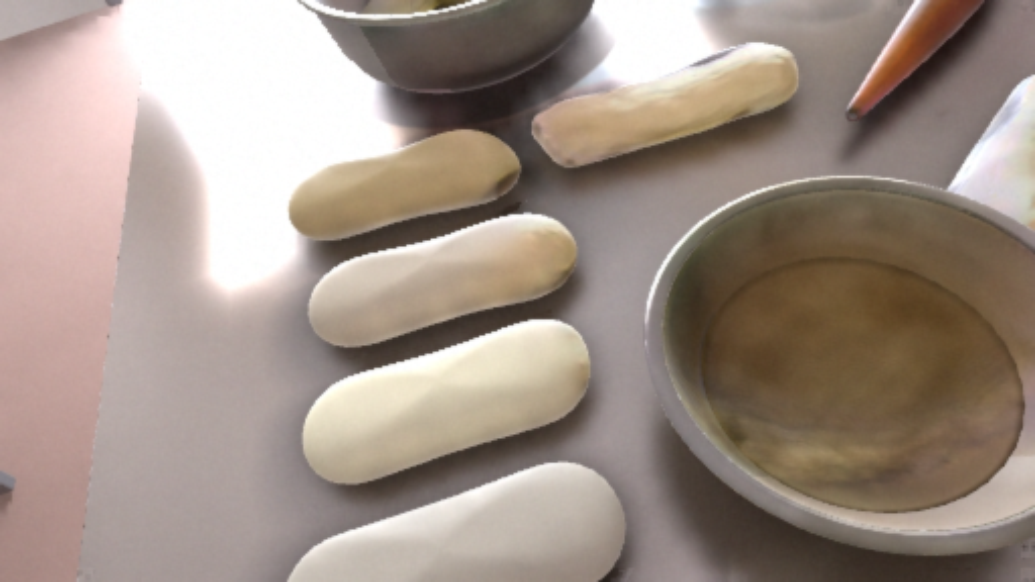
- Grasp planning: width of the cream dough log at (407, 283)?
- My estimate is 1.7 inches.
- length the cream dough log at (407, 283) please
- About 5.5 inches, I think.
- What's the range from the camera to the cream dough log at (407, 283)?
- Looks like 13.6 inches.
